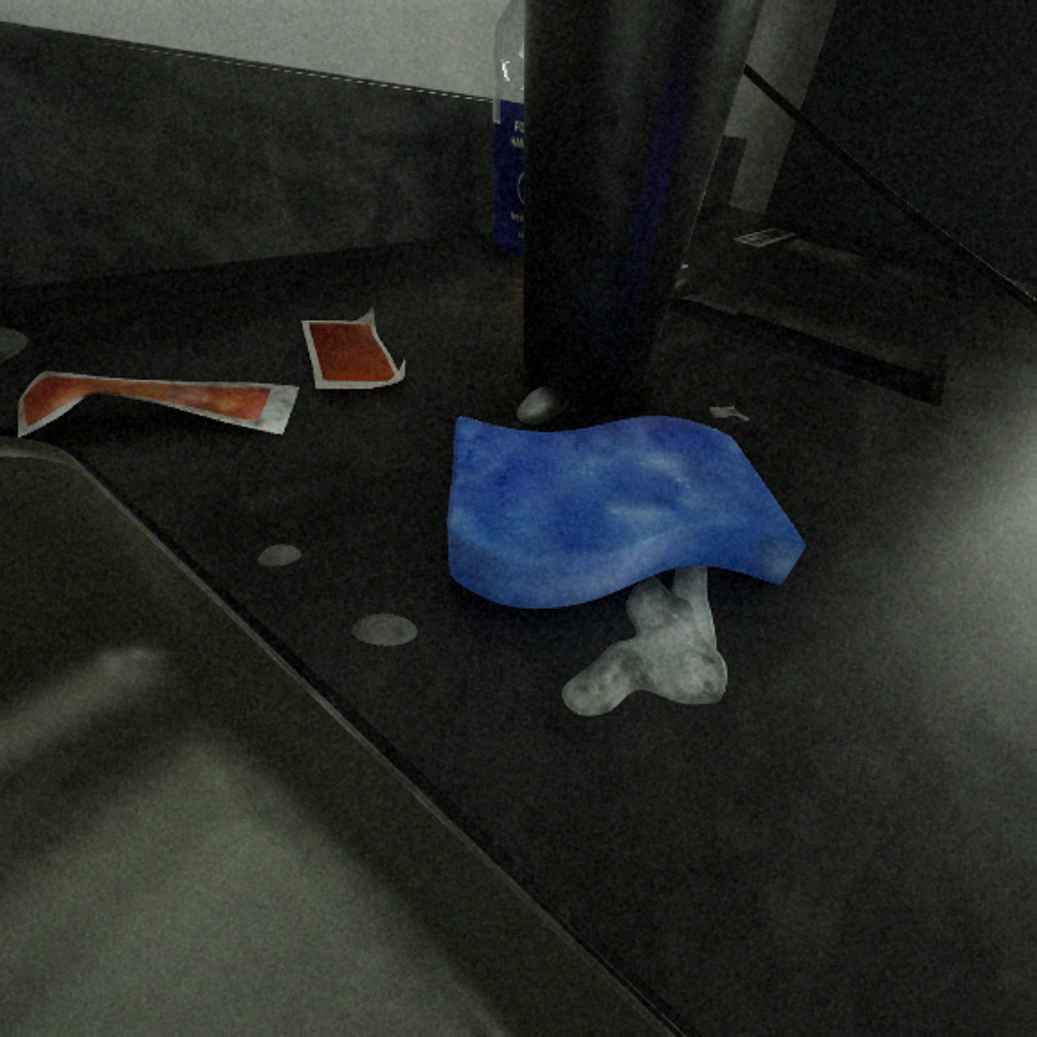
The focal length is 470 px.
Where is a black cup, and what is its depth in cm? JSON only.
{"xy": [595, 74], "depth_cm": 15.5}
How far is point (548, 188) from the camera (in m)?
0.18
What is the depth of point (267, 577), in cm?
13.4
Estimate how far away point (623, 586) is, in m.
0.15
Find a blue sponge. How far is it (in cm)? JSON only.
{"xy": [663, 501], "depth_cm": 15.4}
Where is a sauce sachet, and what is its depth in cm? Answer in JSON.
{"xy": [335, 346], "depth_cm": 23.0}
